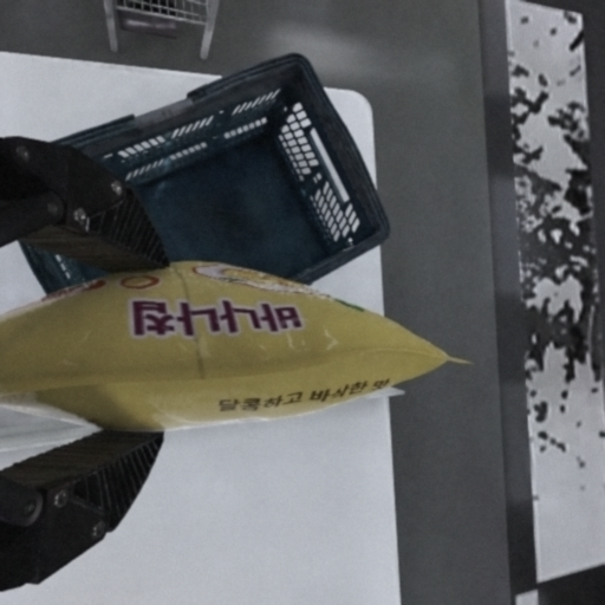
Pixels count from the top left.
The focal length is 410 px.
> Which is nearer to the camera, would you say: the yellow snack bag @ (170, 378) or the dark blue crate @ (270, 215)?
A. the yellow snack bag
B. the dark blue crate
A
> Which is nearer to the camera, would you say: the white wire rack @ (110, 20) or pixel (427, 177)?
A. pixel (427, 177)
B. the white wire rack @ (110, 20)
B
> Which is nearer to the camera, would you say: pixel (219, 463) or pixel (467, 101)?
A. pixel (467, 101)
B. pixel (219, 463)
B
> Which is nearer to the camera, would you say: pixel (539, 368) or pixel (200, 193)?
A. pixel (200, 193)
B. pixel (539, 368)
A
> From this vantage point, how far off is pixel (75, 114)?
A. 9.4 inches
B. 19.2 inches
B
